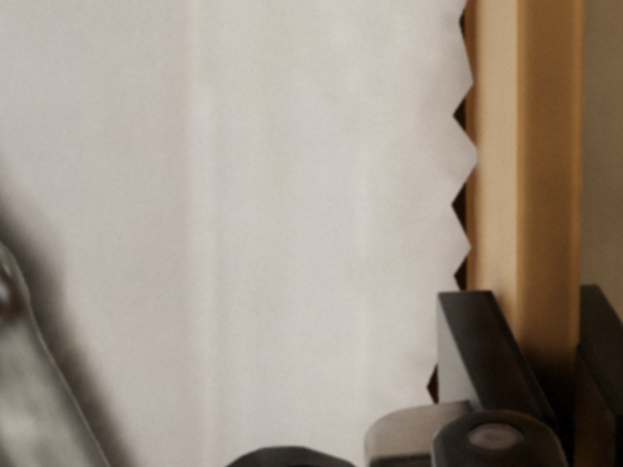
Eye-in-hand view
A string stretched from pixel (439, 353) to pixel (38, 258) would measure 0.067 m.
The z-distance from the camera to pixel (38, 258) is 0.200 m.
Pixel (276, 207) appears at a camera distance of 0.195 m.
